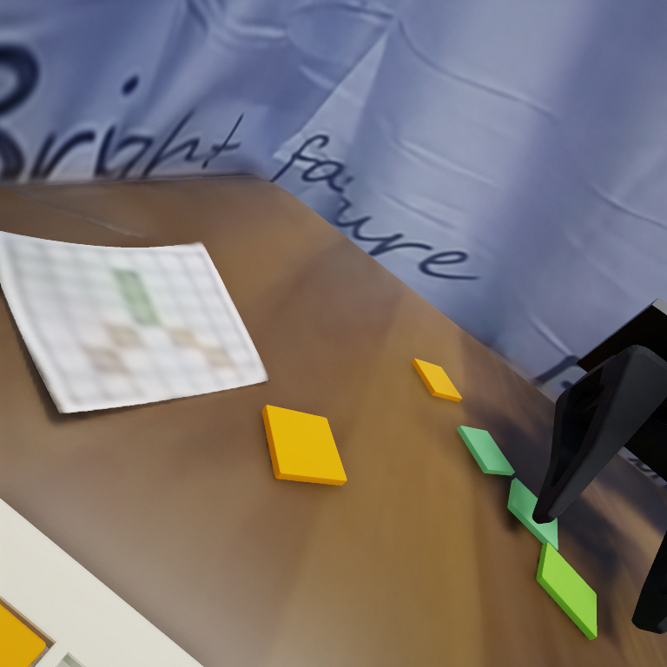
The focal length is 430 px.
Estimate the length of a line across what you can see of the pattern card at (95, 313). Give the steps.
Actual size ~ 7.5 cm
Edges: (16, 324), (230, 297)
Apparent size = sqrt((230 - 16)**2 + (324 - 297)**2) = 216 px
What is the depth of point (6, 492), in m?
0.083
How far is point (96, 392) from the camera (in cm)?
10.7
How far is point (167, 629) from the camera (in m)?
0.083
